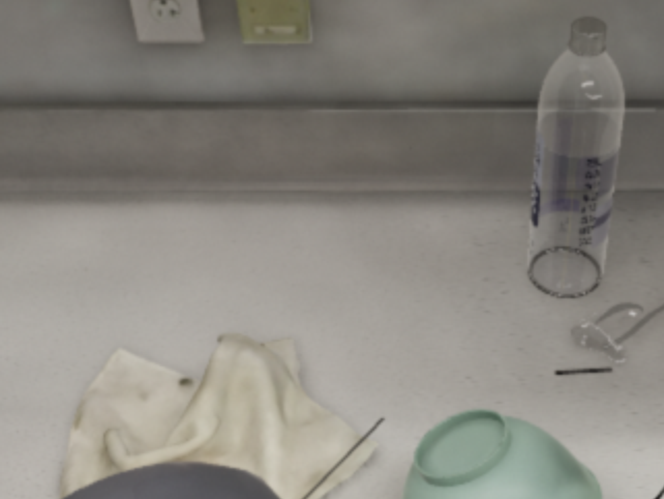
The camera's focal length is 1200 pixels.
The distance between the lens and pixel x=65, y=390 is 114cm.
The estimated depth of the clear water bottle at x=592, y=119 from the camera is 104cm.
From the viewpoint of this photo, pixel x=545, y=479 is 89cm away.
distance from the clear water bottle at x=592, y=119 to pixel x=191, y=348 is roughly 44cm
